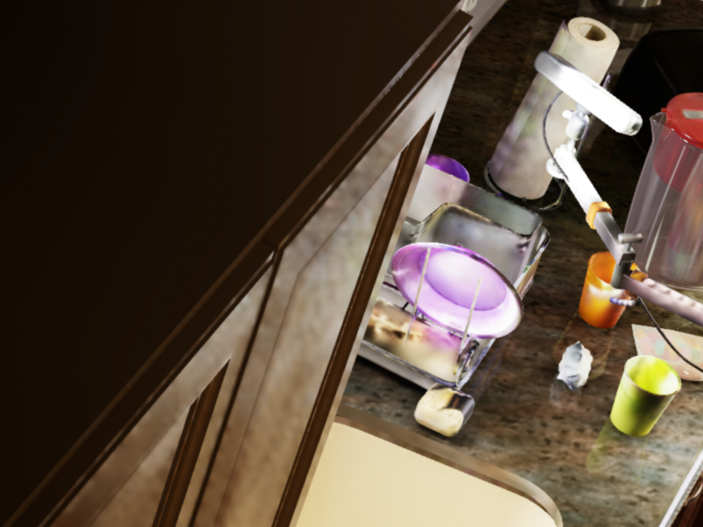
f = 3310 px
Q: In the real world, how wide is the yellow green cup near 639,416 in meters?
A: Roughly 0.07 meters.
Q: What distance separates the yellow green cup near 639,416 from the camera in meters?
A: Roughly 4.42 meters.
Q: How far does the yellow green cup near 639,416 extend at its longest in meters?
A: Roughly 0.11 meters.
